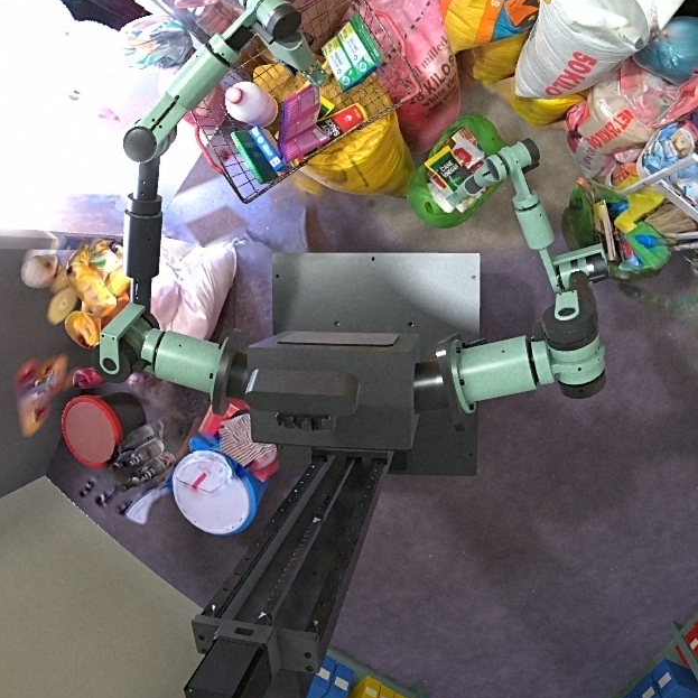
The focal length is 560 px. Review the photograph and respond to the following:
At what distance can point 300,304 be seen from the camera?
1.433 meters

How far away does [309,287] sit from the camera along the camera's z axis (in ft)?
4.666

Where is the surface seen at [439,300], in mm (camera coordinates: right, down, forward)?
(223, -118, 1365)

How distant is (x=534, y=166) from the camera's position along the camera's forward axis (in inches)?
43.16

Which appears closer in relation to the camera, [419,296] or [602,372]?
[602,372]

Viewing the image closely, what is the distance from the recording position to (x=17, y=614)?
4.956 feet

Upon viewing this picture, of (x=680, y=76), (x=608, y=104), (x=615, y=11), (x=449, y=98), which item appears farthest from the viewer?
(x=449, y=98)

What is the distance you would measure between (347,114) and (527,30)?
51.9 cm

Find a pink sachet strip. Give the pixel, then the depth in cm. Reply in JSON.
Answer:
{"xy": [292, 126], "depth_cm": 115.0}

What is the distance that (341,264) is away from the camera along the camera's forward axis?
1398mm

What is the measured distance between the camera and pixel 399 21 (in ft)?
4.210

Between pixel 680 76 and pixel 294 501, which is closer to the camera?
pixel 294 501

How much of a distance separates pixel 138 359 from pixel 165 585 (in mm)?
1487

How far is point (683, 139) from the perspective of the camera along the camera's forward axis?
106.2cm

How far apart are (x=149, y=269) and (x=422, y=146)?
91.6cm

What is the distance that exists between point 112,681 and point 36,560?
20.41 inches

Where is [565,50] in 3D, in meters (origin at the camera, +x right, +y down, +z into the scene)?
(0.445, -0.621, 0.994)

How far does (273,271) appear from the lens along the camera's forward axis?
1.434 m
